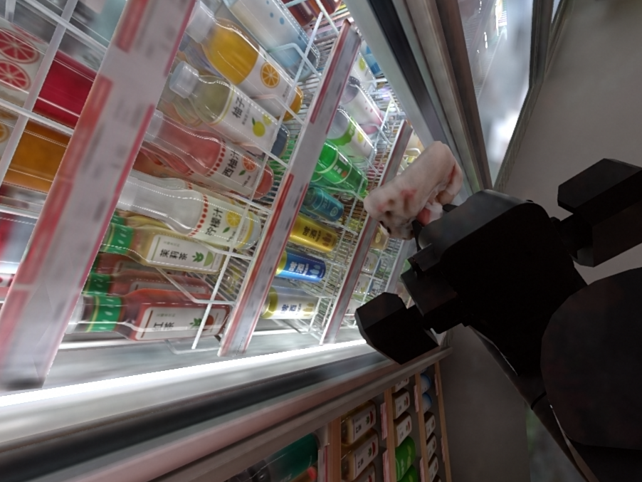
The distance between the camera and the spot at [408, 30] comes out to 36.1 centimetres.
Depth comparison of the spot at [630, 374] and the spot at [532, 342]: the farther is the spot at [532, 342].
Weighing the spot at [419, 405] against the spot at [265, 416] for camera distance, the nearer is the spot at [265, 416].
Relative to the camera, the spot at [531, 373] sits at a depth of 12.4 centimetres.
The depth of the spot at [517, 255] is 11.5 centimetres.
